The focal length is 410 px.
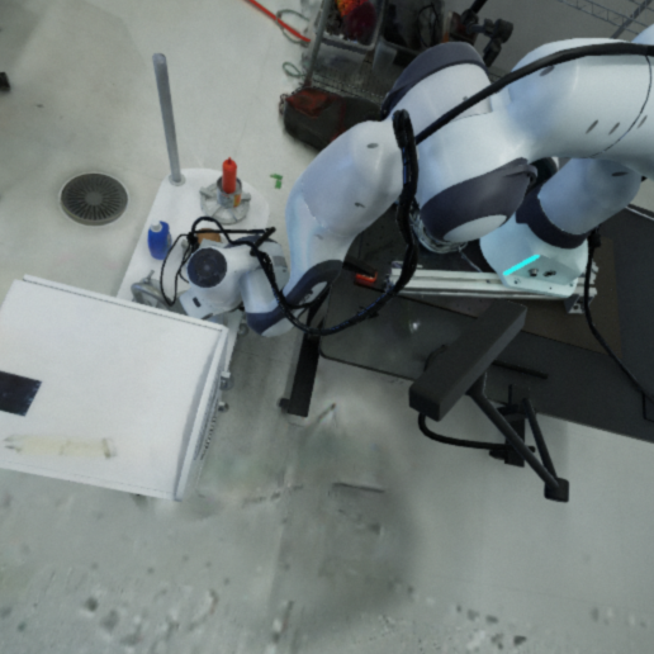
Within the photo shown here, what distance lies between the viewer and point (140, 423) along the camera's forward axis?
1.766 feet

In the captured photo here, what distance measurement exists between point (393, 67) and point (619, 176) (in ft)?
4.971

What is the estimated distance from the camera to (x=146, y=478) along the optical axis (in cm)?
51.8

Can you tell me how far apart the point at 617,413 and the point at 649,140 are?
0.588 meters

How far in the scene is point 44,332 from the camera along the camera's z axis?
1.787ft

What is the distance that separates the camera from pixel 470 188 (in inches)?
17.00

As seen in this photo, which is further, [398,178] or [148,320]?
[148,320]

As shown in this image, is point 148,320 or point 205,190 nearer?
point 148,320

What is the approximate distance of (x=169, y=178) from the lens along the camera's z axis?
1.101 meters

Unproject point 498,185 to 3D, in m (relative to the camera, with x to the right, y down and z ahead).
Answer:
(0.174, -0.143, 0.430)

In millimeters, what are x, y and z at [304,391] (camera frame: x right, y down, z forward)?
(-79, 221, 1376)

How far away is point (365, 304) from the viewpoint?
778 millimetres

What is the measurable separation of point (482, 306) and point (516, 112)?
46.4 cm

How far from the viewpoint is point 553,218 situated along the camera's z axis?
69.8 centimetres

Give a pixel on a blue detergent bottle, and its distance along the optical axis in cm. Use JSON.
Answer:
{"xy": [165, 241], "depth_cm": 96.5}

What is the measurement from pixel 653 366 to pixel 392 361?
24.00 inches

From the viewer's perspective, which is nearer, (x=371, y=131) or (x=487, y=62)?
(x=371, y=131)

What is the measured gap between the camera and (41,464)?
49.1 cm
